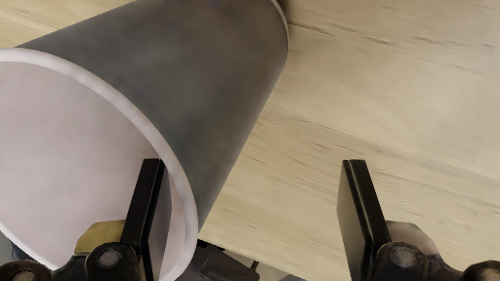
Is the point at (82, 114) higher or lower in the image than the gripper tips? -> higher
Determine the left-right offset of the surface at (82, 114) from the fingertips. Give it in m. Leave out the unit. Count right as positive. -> -0.073
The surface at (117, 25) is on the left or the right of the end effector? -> left
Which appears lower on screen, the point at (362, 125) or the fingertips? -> the fingertips
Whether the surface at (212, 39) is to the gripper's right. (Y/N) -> N
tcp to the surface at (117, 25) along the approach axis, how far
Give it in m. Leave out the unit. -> 0.025
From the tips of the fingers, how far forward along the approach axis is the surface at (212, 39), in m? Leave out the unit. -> 0.040
